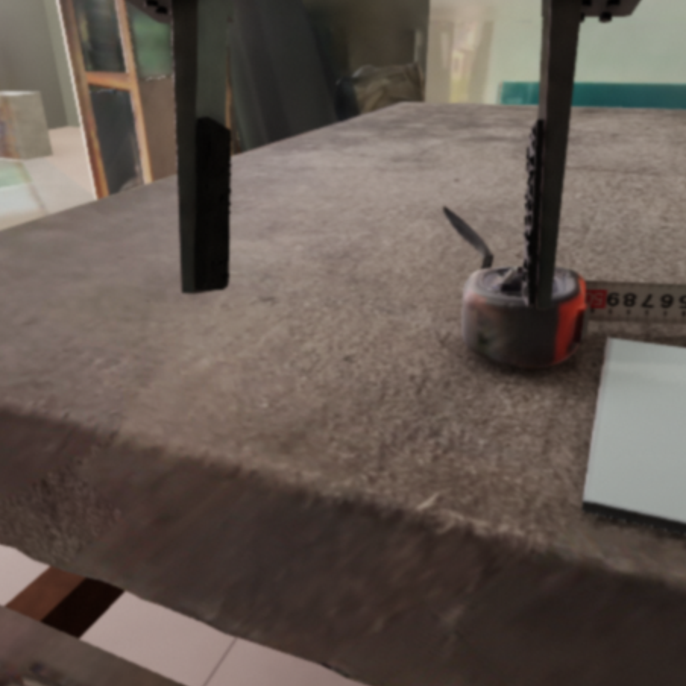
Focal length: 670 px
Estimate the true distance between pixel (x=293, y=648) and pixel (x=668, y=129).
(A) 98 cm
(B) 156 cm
A
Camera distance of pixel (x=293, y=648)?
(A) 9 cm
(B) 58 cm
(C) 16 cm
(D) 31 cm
D
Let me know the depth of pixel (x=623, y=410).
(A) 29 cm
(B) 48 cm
A
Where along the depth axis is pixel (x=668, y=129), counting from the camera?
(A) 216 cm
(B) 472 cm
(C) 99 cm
C
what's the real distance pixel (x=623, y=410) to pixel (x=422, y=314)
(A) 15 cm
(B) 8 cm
A
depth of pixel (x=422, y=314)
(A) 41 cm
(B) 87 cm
A
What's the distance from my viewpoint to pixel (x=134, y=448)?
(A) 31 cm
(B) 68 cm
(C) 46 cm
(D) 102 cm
A
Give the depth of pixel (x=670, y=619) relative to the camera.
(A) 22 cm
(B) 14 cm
A
